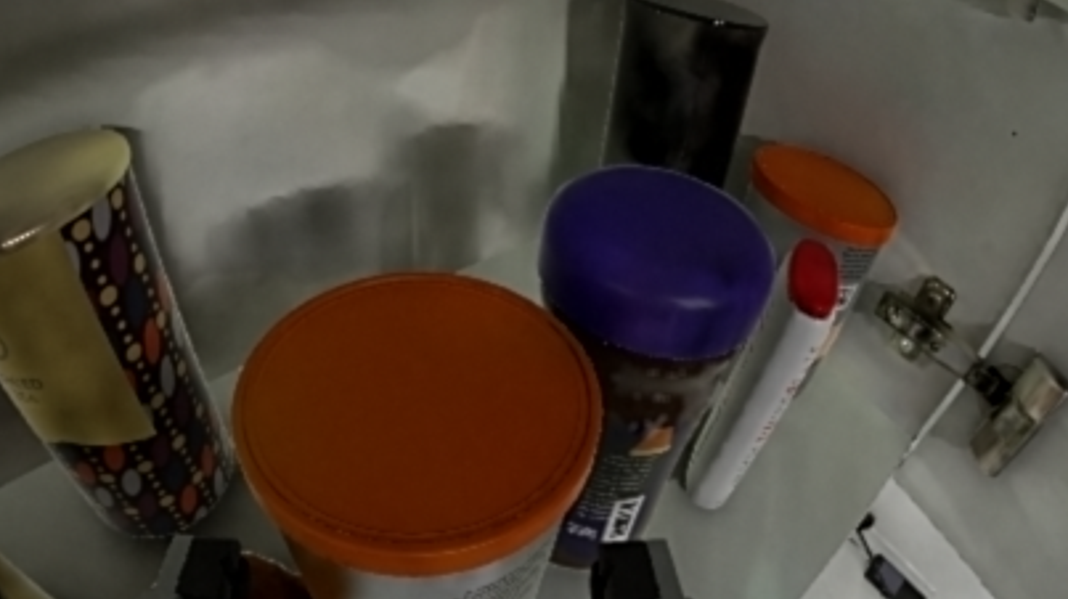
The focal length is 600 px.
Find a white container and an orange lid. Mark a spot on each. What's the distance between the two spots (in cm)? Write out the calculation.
White container: pixel (753, 404), depth ≈ 19.9 cm
Orange lid: pixel (393, 430), depth ≈ 11.4 cm
Offset across the image ≈ 12.1 cm
Depth offset = 19.9 - 11.4 = 8.5 cm
Straight-line distance = √(offset across the image² + depth offset²) = √(12.1² + 8.5²) = 14.8 cm
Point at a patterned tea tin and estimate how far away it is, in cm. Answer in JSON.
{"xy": [125, 345], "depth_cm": 17.2}
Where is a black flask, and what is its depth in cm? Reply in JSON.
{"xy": [663, 117], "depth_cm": 24.2}
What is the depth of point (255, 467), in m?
0.106
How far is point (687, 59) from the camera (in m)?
0.218
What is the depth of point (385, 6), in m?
0.222
